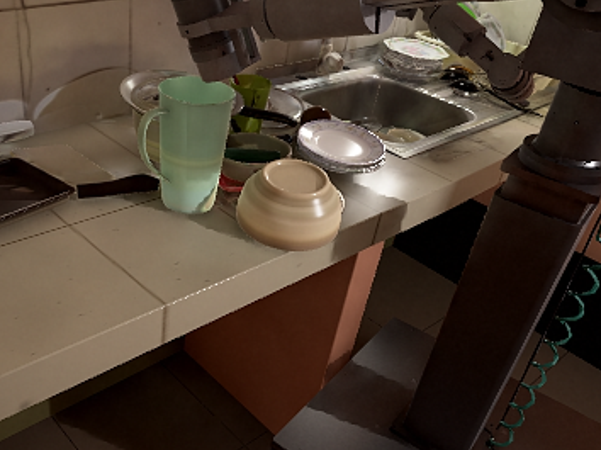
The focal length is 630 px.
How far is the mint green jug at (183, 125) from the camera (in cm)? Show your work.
Real size ~ 23.0 cm
Opposite edges: (167, 207), (193, 76)
Size in the image = sqrt((193 - 167)**2 + (207 - 76)**2) = 134 px
Distance from the camera = focal length * real size / size in the image = 630 * 23.0 / 134 = 108.1 cm
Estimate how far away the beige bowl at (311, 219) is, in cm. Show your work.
Real size ~ 18.1 cm
Opposite edges: (235, 205), (340, 205)
Size in the image = 340 - 235 = 105 px
Distance from the camera = focal length * real size / size in the image = 630 * 18.1 / 105 = 108.6 cm
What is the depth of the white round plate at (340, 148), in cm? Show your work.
Real size ~ 19.1 cm
Opposite edges: (299, 131), (385, 153)
Size in the image = sqrt((385 - 299)**2 + (153 - 131)**2) = 89 px
Distance from the camera = focal length * real size / size in the image = 630 * 19.1 / 89 = 135.2 cm
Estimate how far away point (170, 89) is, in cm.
108.0
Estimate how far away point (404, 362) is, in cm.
153.9
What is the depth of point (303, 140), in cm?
134.9
